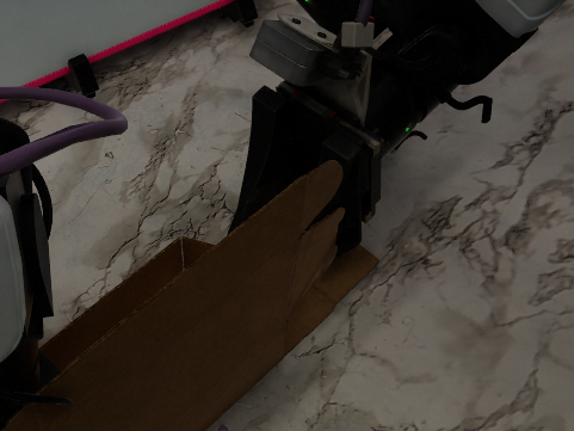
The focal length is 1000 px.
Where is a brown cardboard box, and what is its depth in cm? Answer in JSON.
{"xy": [137, 352], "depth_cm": 47.6}
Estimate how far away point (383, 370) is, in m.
0.655
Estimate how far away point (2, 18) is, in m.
0.755
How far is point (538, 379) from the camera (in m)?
0.653
